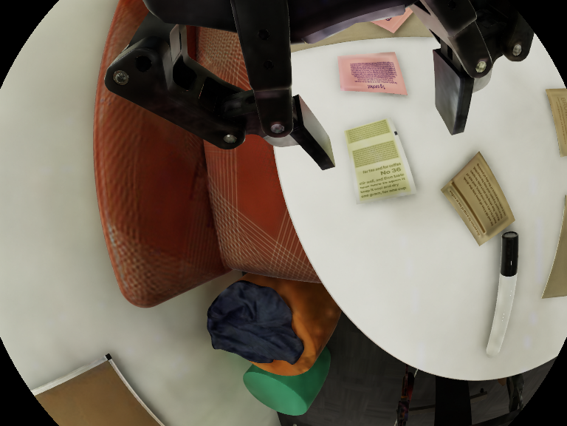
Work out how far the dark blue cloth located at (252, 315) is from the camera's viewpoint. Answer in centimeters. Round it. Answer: 62
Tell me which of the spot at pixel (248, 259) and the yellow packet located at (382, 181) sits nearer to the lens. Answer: yellow packet located at (382, 181)
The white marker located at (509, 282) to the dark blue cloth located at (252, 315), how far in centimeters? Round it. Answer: 66
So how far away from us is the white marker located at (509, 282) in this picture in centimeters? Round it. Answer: 10
